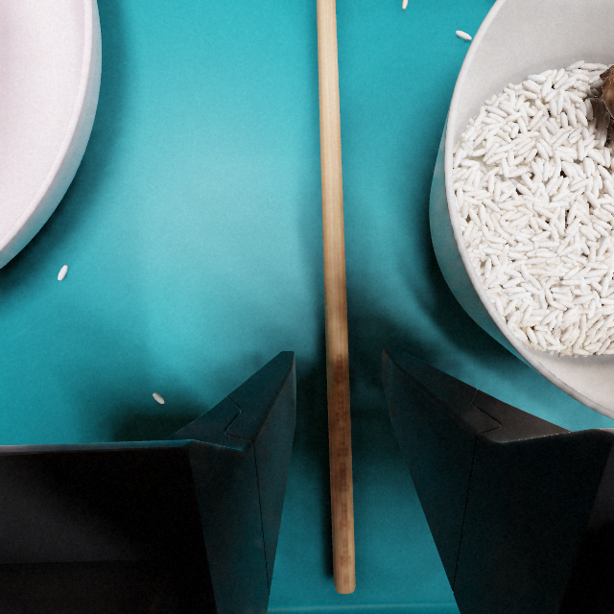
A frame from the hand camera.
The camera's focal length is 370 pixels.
Which is farther away in this picture, the point at (480, 295) or the white rice at pixel (560, 307)? Answer in a sentence.

Of the point at (480, 295) and the white rice at pixel (560, 307), the more distant from the viewpoint is the white rice at pixel (560, 307).

Is the wooden chopstick at pixel (324, 38) out past 7 cm from the camera?

Yes.

From the camera's point of view, which is nearer: the white grey bowl at pixel (531, 24) or the point at (160, 115)? Answer in a sentence.

Of the white grey bowl at pixel (531, 24) and the point at (160, 115), the shallower in depth is the white grey bowl at pixel (531, 24).

Quick one: depth of the point at (258, 317)? Answer in a sentence.

In camera coordinates, the point at (258, 317) has a depth of 12.6 cm.

need distance the wooden chopstick at pixel (324, 38) to the white grey bowl at pixel (531, 24)
Answer in a sentence.

From the wooden chopstick at pixel (324, 38) to the white grey bowl at pixel (531, 24) it is 5.9 cm.

Give me the depth of the point at (304, 268). Answer in a sentence.

From the viewpoint of this photo, the point at (304, 268) is 12.6 cm away.

Calculate the distance from the white rice at pixel (560, 307) to the point at (480, 295). Answer in a sentence.

The distance of the white rice at pixel (560, 307) from the point at (480, 295) is about 5.5 cm.

